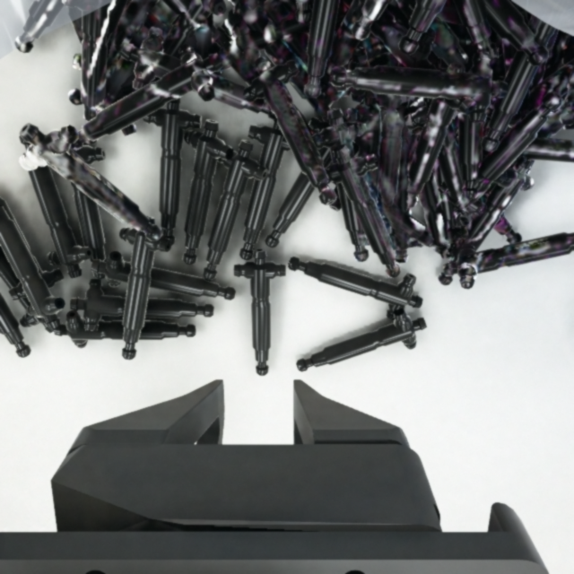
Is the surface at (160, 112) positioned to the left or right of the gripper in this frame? left
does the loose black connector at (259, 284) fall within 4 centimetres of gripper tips no
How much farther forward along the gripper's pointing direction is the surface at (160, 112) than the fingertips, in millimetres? about 50 millimetres
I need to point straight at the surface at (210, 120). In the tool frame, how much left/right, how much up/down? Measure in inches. left 0.7 inches, then up 3.4 inches
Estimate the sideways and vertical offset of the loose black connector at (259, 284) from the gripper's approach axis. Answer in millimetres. left 1 millimetre, up 23 millimetres
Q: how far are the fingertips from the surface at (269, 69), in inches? about 4.5 inches
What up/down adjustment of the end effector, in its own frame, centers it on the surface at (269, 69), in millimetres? up 104 millimetres
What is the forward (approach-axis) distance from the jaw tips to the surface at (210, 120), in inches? about 1.9 inches
